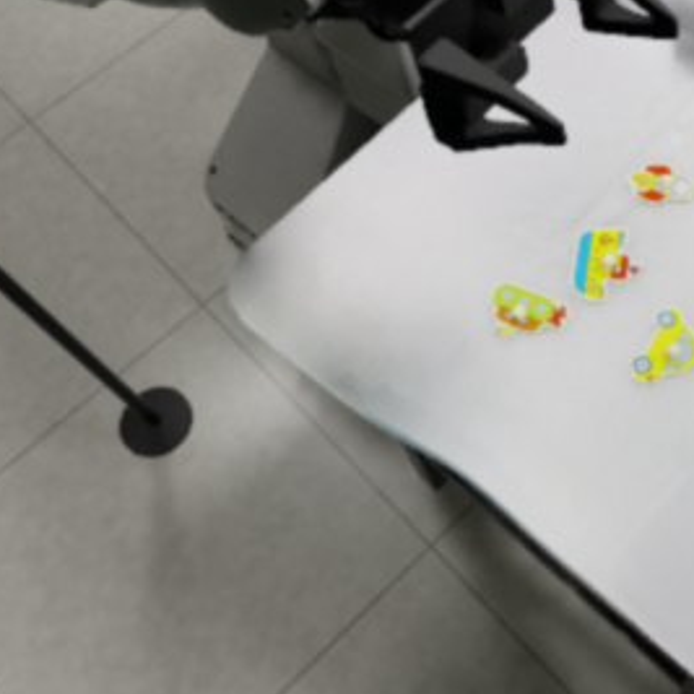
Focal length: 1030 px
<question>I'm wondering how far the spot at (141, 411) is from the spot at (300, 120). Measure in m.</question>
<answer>0.6 m</answer>
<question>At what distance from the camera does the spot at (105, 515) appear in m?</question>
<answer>1.7 m</answer>
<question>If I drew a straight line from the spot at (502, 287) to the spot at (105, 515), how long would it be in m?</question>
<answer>1.0 m</answer>
